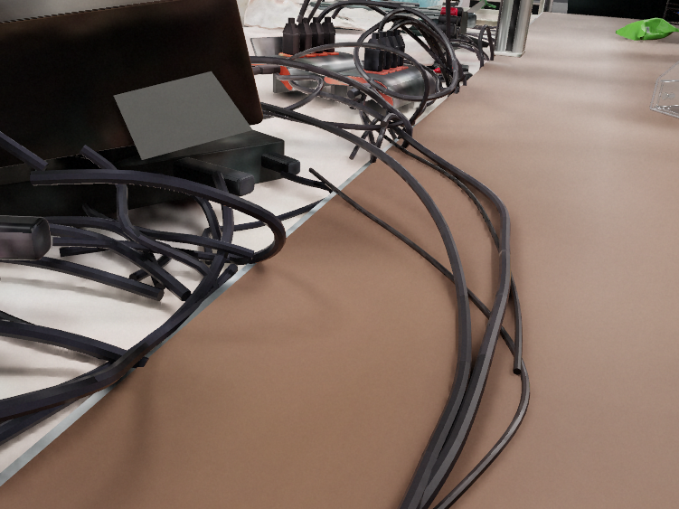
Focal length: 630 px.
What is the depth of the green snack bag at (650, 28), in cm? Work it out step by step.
Actual size ≈ 11.7 cm
Edges: (615, 31), (675, 27)
Apparent size = sqrt((675 - 615)^2 + (31 - 27)^2) = 60 px
Distance from the camera = focal length * actual size / apparent size = 630 * 11.7 / 60 = 122.8 cm
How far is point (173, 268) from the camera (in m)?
0.27
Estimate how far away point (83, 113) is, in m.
0.26
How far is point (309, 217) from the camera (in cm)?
31.6
